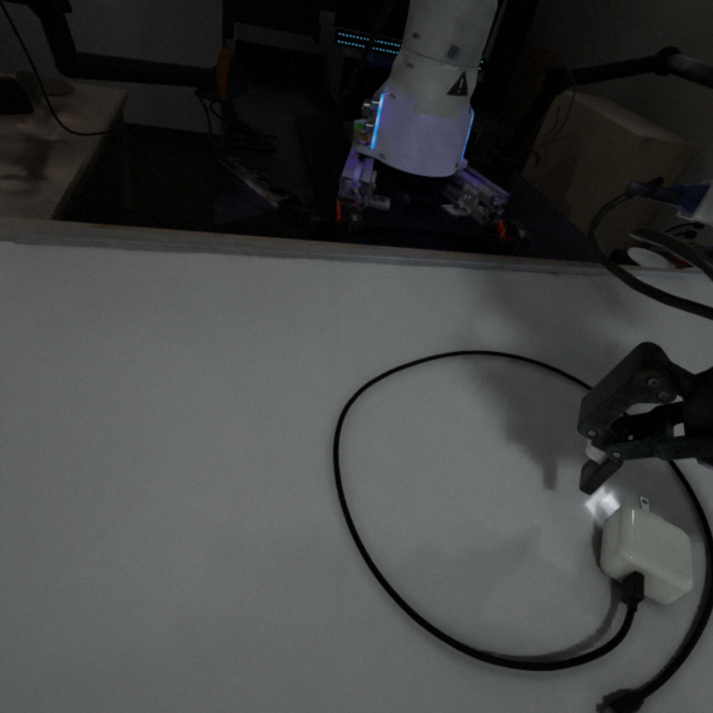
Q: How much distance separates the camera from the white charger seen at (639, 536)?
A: 29.4 cm
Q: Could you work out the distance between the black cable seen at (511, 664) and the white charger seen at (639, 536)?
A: 11.9 cm
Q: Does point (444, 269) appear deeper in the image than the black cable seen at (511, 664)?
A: yes
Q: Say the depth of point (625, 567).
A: 28.8 cm
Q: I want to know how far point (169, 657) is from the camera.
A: 22.5 cm
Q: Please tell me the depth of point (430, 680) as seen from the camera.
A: 23.9 cm
